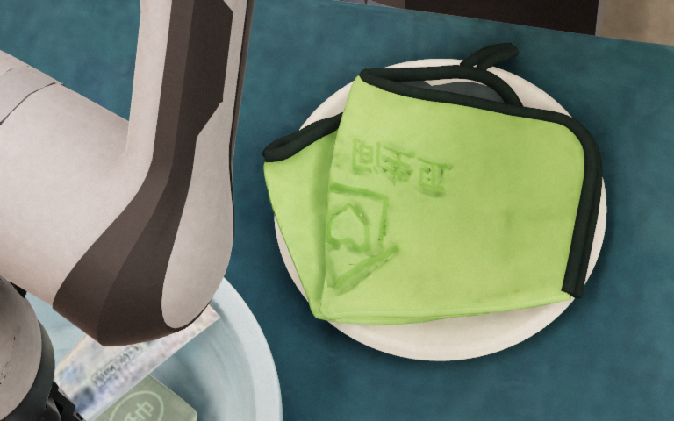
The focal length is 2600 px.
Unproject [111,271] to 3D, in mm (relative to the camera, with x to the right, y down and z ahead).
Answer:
(-104, 28, 1196)

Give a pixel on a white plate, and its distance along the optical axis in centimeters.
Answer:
(419, 342), 157.6 centimeters

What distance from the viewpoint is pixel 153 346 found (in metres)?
1.502

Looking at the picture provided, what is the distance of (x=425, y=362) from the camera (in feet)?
5.221

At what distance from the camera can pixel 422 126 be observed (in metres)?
1.630

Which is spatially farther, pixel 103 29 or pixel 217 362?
pixel 103 29

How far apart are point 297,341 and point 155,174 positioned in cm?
42.9

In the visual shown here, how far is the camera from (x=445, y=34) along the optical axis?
1.686 meters

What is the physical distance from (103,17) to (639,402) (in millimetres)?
434

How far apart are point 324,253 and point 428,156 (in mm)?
93

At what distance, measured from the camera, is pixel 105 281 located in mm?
1198

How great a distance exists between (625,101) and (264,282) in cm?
26.0

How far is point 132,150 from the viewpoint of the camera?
1.190 m

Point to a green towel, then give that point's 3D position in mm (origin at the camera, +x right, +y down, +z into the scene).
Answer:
(422, 199), at (53, -7, 1614)

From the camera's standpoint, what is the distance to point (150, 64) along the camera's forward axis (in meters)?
1.168

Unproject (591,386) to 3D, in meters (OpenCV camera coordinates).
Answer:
(0.155, 0.107, 1.581)

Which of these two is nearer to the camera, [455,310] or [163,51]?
[163,51]

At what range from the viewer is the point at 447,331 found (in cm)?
158.5

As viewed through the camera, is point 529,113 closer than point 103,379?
No
